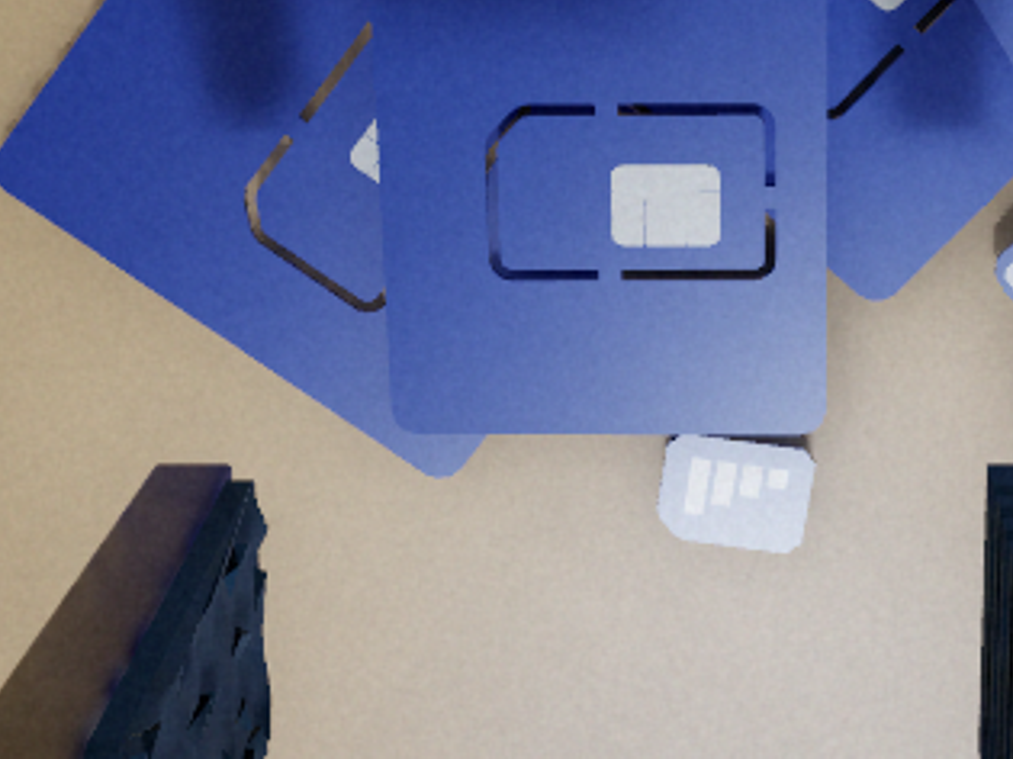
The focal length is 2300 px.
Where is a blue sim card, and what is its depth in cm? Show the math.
Location: (683, 348)
Edges: (379, 159), (825, 159)
Apparent size = 825 - 379 = 446 px
Actual size: about 4.3 cm
Distance = focal length * actual size / apparent size = 2300 * 4.3 / 446 = 22.2 cm
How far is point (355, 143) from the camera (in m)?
0.225
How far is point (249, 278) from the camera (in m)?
0.228
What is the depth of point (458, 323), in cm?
22.8
